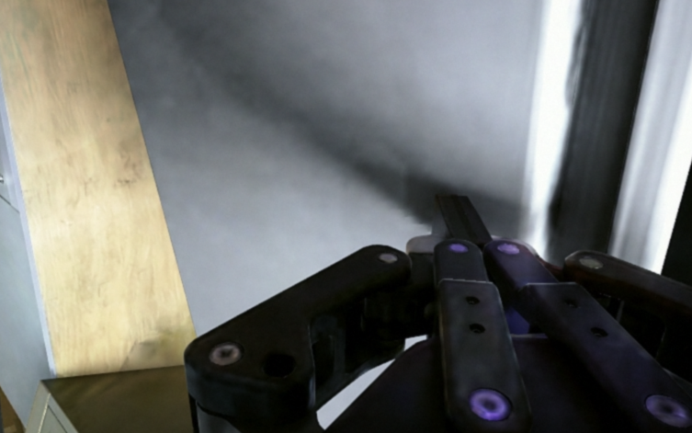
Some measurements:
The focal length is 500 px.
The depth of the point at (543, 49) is 0.133 m.
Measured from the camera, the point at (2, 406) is 1.513 m away.
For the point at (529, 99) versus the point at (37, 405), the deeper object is the point at (37, 405).
